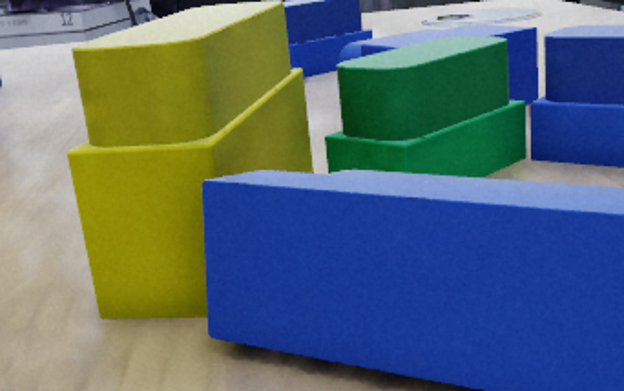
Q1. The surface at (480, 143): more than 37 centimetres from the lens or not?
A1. Nope.

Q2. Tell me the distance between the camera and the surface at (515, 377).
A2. About 13.9 centimetres.

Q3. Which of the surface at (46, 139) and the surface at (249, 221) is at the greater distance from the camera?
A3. The surface at (46, 139).

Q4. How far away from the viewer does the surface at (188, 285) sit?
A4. About 19.0 centimetres.

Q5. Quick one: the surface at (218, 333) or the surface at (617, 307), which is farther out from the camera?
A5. The surface at (218, 333).

